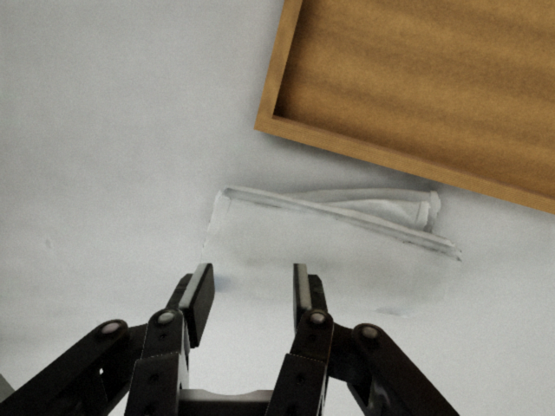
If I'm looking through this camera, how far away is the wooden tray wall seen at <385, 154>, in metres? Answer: About 0.165m from the camera.
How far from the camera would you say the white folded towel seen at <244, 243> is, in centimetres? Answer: 17.5cm or so.
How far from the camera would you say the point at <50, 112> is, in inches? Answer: Close to 7.2in.
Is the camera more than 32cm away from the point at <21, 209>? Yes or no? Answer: No
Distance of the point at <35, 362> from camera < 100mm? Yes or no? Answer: No
